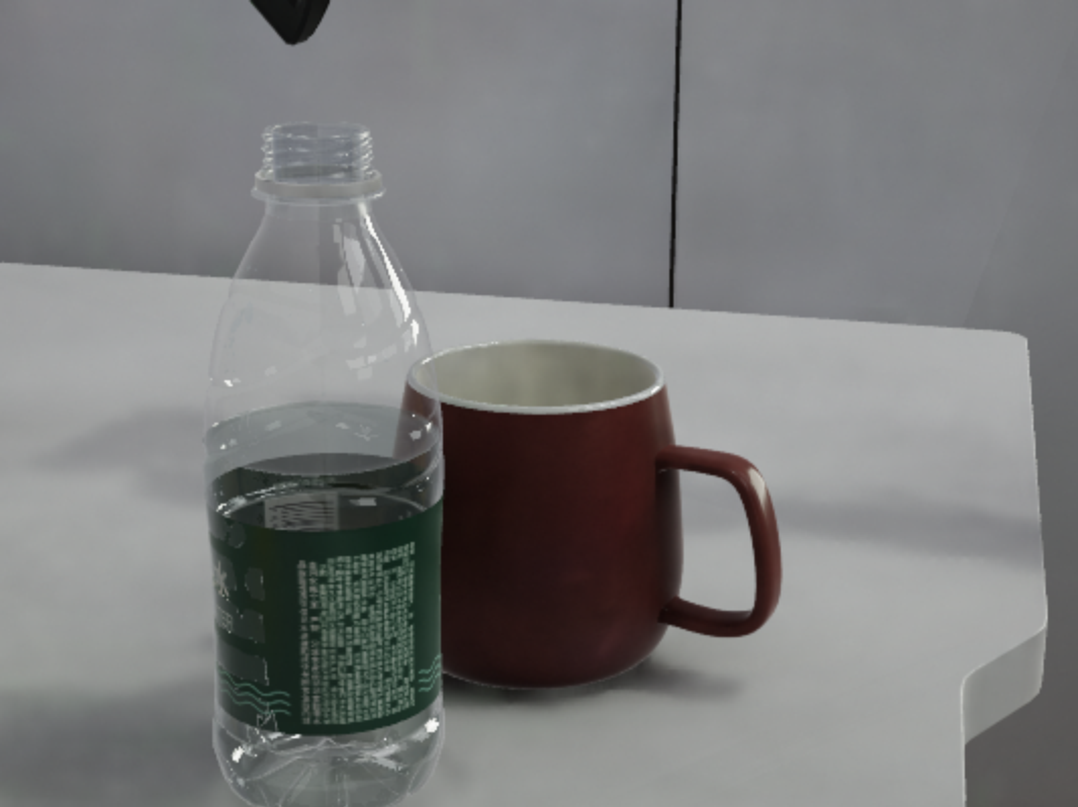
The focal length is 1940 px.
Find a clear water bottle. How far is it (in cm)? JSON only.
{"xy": [369, 474], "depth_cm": 47.0}
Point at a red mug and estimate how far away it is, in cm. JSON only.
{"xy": [557, 597], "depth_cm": 55.9}
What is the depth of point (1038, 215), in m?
1.048
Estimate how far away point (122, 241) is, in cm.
110.7
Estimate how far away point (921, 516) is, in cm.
73.5
